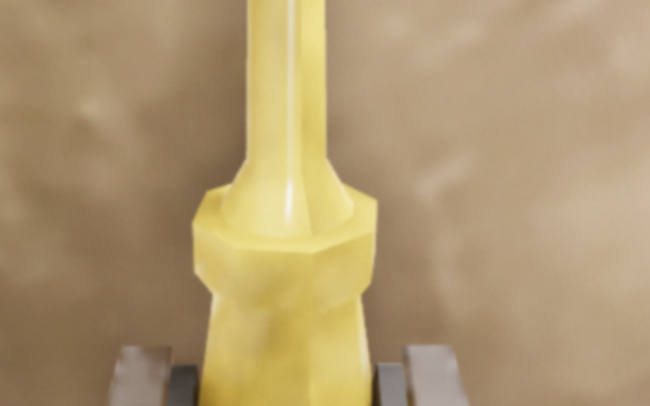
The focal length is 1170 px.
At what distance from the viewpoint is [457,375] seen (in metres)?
0.089

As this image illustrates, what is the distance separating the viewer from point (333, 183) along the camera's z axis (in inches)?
3.19

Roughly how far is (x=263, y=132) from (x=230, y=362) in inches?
0.68

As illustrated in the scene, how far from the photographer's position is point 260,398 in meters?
0.083

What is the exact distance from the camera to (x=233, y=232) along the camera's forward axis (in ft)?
0.261

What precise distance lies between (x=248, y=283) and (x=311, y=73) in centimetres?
1.5

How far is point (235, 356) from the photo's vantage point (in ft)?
0.272

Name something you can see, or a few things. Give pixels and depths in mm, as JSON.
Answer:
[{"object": "yellow screwdriver", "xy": [292, 270], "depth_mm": 78}]

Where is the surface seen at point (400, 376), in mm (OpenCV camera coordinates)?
(6, 13, 90)

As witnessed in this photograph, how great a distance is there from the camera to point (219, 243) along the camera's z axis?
0.079 meters

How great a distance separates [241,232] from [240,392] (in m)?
0.012

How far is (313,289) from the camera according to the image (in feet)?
0.257

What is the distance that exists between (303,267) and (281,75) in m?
0.013

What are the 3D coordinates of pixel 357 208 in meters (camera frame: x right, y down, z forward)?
(0.002, 0.000, 0.083)

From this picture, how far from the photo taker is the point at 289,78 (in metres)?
0.076
